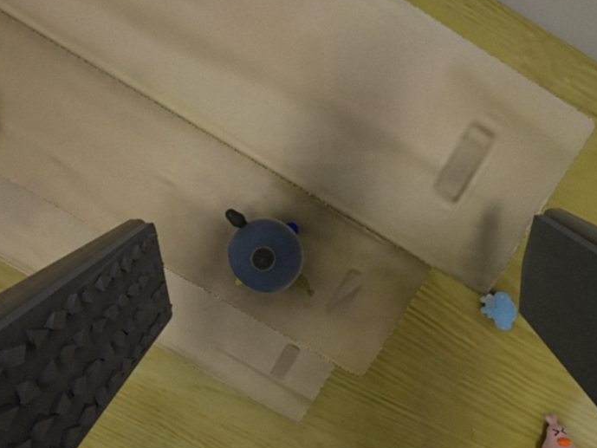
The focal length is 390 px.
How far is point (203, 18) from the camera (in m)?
0.110
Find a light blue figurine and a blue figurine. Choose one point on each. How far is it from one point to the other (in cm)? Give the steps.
Light blue figurine: pixel (502, 303), depth ≈ 26.3 cm
Blue figurine: pixel (258, 253), depth ≈ 12.2 cm
Gap in the image plane ≈ 14.7 cm
Depth gap = 26.3 - 12.2 = 14.1 cm
Straight-line distance = sqrt(gap in the image plane^2 + depth gap^2) = sqrt(14.7^2 + 14.1^2) = 20.4 cm
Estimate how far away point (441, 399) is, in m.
0.296
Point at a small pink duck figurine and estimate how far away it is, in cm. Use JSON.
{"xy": [558, 445], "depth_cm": 28.1}
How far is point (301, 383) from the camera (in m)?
0.245
